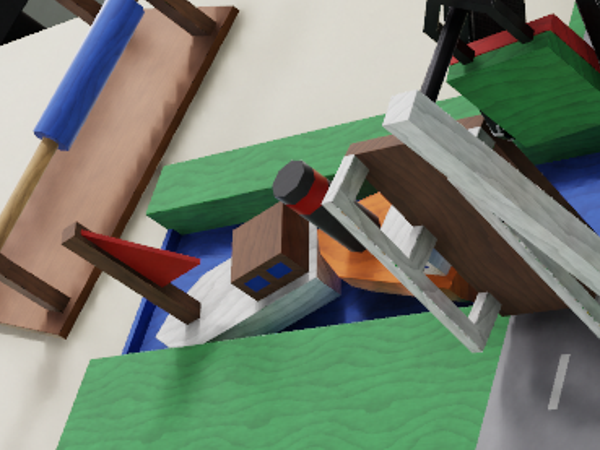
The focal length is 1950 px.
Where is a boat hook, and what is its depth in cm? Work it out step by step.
Pixel: (101, 36)
Opposite edges: (48, 103), (84, 123)
Span in pixels = sqrt((84 - 48)^2 + (123 - 103)^2) = 41 px
True span ≈ 1.9 cm
Distance = focal length * true span / span in pixels = 1950 * 1.9 / 41 = 90.4 cm
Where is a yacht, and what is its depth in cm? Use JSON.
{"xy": [257, 276], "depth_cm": 77.4}
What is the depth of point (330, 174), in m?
0.797
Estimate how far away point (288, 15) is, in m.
0.945
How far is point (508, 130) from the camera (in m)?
0.577
